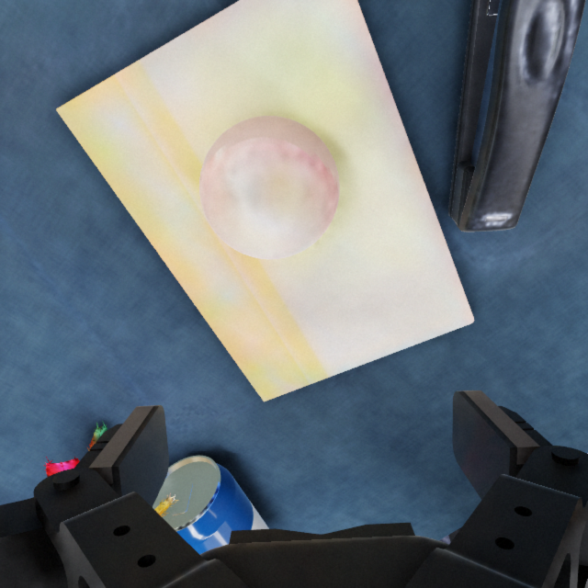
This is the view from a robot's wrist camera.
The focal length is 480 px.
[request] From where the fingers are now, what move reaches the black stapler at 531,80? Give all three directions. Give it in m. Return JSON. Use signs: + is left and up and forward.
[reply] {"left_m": -0.089, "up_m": 0.114, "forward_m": 0.060}
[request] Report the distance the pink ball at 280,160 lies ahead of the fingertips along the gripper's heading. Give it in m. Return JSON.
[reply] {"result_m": 0.055}
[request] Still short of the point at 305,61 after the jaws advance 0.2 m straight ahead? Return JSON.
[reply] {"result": false}
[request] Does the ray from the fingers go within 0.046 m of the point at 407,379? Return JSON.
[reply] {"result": false}
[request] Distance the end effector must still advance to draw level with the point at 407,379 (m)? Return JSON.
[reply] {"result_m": 0.172}
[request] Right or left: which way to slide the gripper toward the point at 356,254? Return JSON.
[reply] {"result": "right"}
